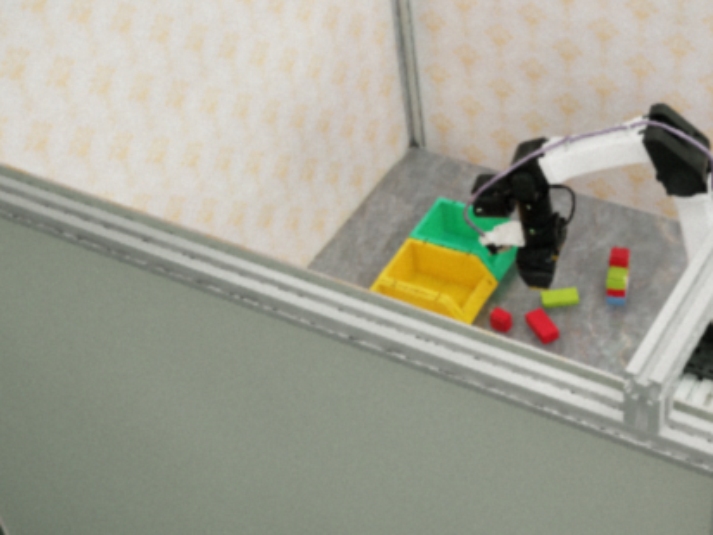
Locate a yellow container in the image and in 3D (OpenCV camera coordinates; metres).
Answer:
(454, 283), at (0.181, 0.030, 2.540)

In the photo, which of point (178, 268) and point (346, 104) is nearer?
point (178, 268)

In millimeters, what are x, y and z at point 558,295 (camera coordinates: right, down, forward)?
(361, 51, 2469)

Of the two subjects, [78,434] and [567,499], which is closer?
[567,499]

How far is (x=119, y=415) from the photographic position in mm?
1638

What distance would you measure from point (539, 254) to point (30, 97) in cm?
88.8

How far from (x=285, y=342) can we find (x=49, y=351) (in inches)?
16.39

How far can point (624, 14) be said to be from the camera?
2.441 meters

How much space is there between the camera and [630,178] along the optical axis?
8.792 feet

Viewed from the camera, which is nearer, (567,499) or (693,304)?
(693,304)

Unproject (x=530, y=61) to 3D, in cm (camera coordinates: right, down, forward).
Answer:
(33.1, -39.2, 262.3)

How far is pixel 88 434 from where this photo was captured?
67.68 inches

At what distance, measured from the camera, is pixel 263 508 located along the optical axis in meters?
1.592

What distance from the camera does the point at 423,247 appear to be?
2.520m

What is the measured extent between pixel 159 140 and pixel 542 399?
1194 mm

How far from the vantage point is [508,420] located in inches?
48.13

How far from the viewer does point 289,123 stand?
8.148 ft

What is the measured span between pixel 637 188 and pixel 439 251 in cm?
45.4
